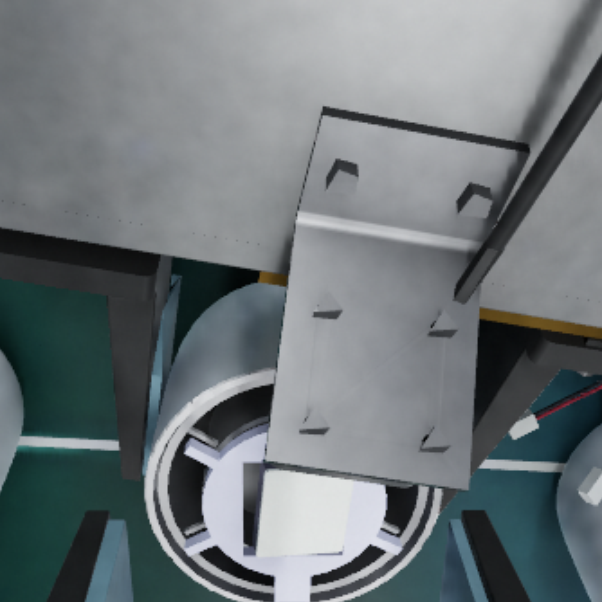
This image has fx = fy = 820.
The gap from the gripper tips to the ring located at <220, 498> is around 0.9 inches.
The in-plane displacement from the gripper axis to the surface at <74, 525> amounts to 2.3 inches left and 1.8 inches down.
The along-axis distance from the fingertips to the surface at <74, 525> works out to 2.9 inches.
